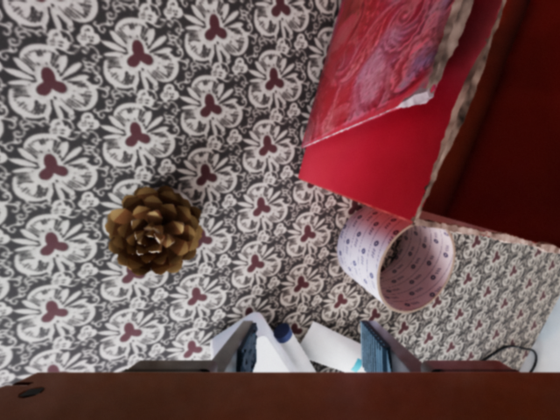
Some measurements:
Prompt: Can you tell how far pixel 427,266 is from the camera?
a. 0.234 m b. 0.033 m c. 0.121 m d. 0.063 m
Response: a

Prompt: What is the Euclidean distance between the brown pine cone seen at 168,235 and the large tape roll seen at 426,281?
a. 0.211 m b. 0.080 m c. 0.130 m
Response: a

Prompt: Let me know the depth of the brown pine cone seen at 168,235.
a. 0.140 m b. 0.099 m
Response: a

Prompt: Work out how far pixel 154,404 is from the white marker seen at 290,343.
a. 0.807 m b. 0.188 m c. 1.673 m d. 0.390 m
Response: b

